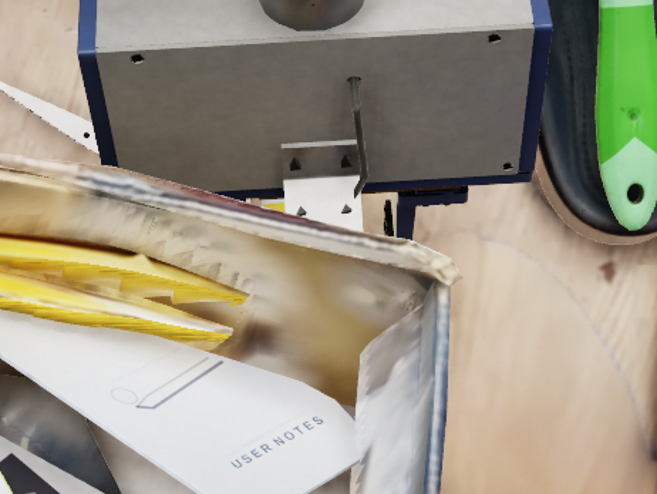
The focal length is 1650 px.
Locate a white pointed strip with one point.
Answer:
[37, 107]

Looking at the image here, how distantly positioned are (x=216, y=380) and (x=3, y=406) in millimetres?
87

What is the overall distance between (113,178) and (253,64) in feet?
0.204

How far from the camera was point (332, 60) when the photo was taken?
540mm

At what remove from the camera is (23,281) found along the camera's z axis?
56.6cm

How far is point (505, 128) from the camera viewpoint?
1.882ft

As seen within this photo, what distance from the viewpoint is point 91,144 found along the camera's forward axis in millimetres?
719

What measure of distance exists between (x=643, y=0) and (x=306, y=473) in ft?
0.812

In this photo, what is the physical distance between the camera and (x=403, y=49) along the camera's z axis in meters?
0.537

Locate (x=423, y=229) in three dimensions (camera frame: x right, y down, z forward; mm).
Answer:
(41, -7, 719)

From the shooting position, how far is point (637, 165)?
673mm

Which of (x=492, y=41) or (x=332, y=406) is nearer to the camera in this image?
(x=492, y=41)

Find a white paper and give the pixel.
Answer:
[222,450]

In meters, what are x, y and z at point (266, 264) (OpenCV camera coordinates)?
(-0.020, 0.006, 0.536)

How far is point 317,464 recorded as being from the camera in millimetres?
554

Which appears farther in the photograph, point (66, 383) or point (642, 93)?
point (642, 93)

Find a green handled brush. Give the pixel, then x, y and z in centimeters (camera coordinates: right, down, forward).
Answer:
[637, 153], at (12.6, -3.8, 67.1)

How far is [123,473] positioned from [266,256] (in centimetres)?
12.8

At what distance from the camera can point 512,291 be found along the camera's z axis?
28.15 inches
